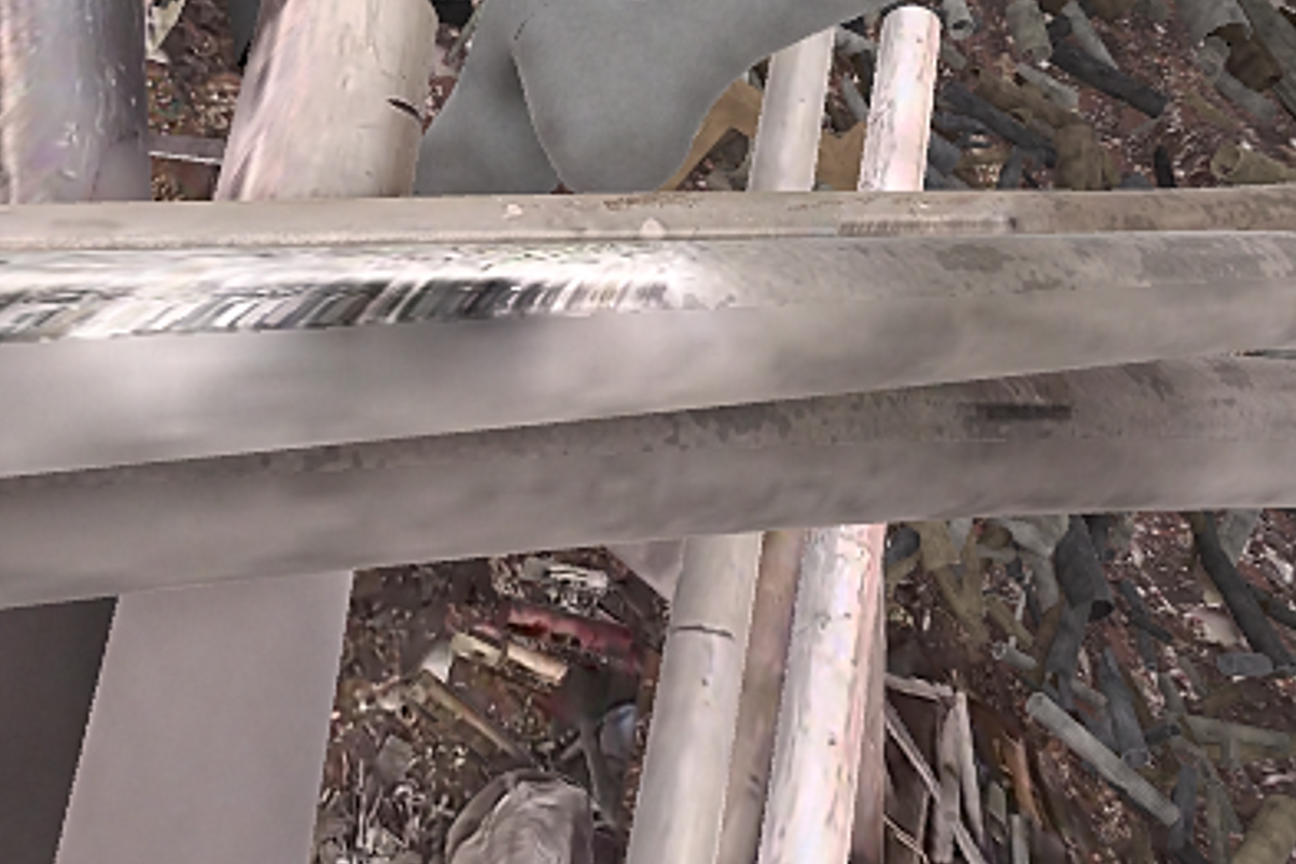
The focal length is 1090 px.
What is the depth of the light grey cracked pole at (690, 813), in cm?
90.0
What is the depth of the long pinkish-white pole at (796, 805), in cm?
90.6
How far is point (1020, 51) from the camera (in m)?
2.10
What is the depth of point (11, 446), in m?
0.34
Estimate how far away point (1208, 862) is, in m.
1.37
